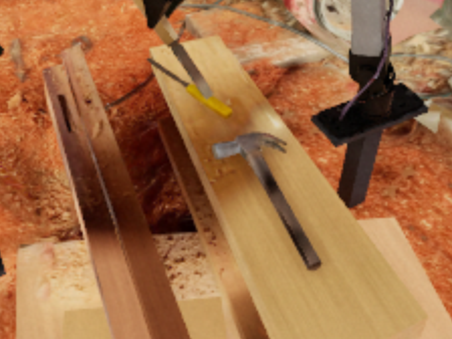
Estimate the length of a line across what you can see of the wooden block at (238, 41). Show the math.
Physical size ≈ 34.7 cm
Endpoints: (185, 24), (300, 62)
Size in pixels = √((300 - 185)² + (62 - 24)²) = 121 px
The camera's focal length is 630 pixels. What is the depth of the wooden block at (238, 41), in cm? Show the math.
Distance from the camera = focal length × physical size / size in pixels = 630 × 34.7 / 121 = 180.7 cm
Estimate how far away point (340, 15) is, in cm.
157.1
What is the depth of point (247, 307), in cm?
105.7
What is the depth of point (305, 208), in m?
1.025
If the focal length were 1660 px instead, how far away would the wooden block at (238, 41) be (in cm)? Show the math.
Distance from the camera = focal length × physical size / size in pixels = 1660 × 34.7 / 121 = 476.0 cm
